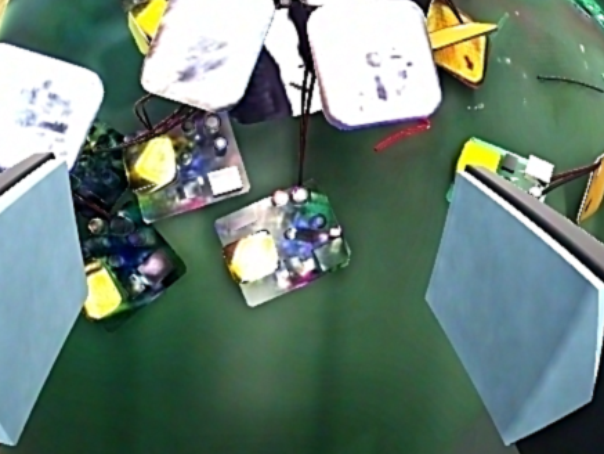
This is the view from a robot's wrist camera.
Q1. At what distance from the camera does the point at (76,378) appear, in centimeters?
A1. 15.6 cm

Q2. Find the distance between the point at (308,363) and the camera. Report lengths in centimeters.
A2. 17.2 cm

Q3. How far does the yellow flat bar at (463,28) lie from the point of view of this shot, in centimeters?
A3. 15.1 cm

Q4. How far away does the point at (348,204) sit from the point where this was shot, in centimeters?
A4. 18.1 cm

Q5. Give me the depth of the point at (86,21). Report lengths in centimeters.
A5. 16.9 cm

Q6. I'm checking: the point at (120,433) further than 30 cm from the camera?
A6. no

